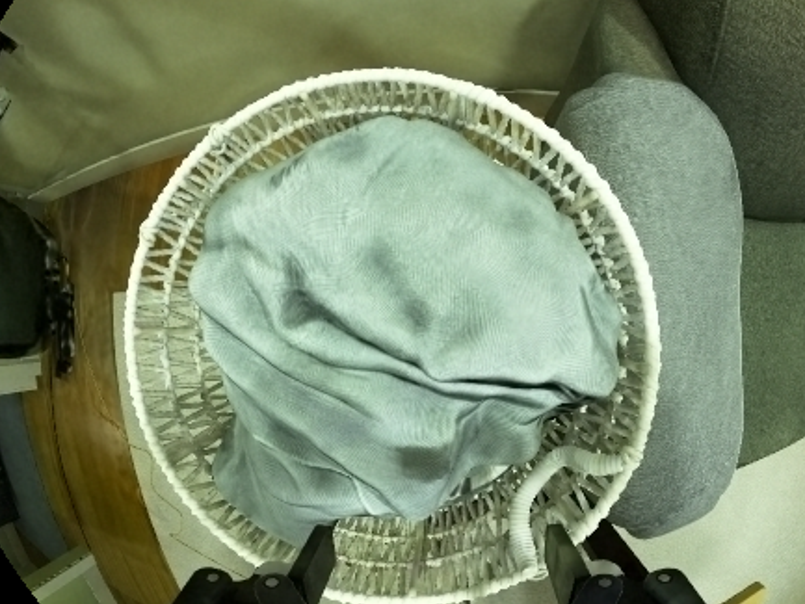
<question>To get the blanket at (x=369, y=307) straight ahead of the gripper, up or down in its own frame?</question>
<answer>up</answer>
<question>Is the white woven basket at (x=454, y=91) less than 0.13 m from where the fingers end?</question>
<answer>no</answer>
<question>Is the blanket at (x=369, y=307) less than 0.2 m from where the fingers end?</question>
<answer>yes</answer>
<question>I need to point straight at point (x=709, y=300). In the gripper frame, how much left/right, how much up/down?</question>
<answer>0.340 m to the right / 0.105 m up</answer>
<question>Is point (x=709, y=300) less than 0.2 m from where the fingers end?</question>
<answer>no</answer>
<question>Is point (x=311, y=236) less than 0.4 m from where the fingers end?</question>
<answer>yes</answer>
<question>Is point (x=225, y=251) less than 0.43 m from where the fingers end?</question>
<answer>yes</answer>
